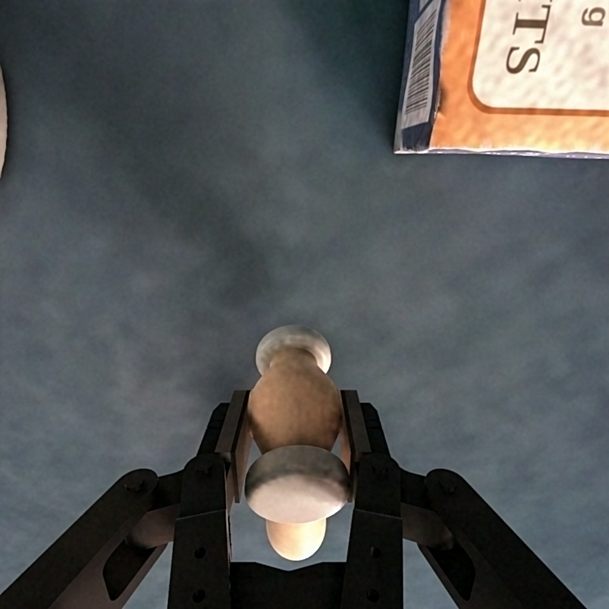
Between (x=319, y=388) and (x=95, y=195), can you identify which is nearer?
(x=319, y=388)

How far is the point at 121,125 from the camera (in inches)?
6.46

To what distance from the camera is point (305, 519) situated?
12.5 centimetres

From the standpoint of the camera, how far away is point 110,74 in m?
0.157

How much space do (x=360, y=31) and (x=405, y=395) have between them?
0.178 m

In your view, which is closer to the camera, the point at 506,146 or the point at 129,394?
the point at 506,146

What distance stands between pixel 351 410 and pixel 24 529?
10.22 inches

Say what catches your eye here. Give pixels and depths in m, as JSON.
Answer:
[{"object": "wooden mallet", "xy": [286, 422], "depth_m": 0.128}]

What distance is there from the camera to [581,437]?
0.745 ft

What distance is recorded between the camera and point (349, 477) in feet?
0.405

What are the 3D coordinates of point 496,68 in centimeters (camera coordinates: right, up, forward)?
(5.8, 7.1, 11.4)

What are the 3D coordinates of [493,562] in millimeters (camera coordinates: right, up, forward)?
(43, -59, 86)

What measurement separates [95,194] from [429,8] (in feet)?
0.507

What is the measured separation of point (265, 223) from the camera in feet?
0.590

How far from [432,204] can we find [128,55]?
146mm

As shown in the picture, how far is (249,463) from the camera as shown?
0.233 meters

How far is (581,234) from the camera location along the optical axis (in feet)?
0.599

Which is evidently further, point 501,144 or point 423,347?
point 423,347
